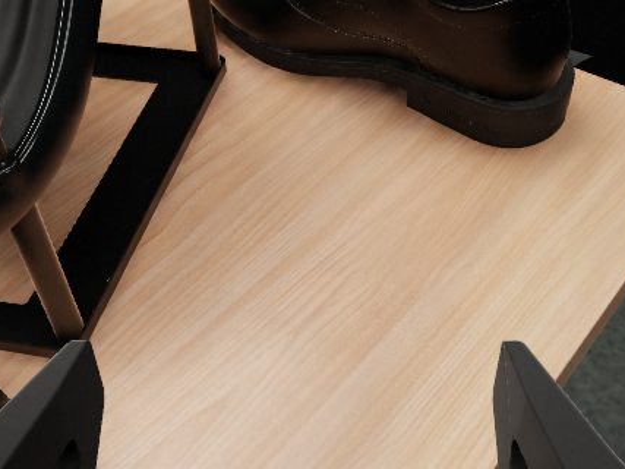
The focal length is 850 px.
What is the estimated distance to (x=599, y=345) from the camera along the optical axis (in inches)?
49.17

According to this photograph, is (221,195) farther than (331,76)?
No

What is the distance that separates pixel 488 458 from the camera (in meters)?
0.375

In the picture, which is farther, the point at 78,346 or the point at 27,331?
the point at 27,331

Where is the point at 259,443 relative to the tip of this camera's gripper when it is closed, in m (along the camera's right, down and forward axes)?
(-0.022, 0.074, 0.251)

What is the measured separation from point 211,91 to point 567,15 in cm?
22.9

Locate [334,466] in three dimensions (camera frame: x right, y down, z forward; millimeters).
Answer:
(10, 103, 377)

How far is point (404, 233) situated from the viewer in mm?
474

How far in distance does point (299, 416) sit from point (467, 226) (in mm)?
152

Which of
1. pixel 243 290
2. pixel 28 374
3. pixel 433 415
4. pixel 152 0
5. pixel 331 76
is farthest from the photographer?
pixel 152 0

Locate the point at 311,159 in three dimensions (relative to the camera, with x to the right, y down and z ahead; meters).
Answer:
(-0.001, -0.046, 0.522)

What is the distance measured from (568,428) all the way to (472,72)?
0.412 metres

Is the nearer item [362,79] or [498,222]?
[498,222]

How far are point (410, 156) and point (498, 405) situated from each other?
1.293 ft

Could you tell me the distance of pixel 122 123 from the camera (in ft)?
1.823

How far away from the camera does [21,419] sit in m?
0.110

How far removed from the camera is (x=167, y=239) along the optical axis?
18.90 inches

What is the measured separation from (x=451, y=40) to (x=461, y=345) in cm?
18.1

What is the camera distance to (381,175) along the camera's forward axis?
1.668 ft

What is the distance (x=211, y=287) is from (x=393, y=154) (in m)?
0.145

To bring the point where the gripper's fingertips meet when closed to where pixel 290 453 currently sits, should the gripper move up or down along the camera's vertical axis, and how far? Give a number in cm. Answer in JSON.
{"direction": "down", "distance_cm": 7.7}

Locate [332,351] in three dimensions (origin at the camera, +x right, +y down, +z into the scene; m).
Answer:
(0.010, 0.058, 0.420)

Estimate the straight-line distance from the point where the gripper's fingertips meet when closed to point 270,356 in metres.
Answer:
0.288

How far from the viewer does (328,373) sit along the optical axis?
41.2 centimetres

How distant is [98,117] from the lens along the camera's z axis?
0.561m

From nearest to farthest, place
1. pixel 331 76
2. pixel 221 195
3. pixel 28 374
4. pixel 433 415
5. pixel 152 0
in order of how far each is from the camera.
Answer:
pixel 433 415 → pixel 28 374 → pixel 221 195 → pixel 331 76 → pixel 152 0

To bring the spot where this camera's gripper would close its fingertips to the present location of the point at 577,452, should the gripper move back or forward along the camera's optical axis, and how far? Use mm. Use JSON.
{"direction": "back", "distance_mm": 35}
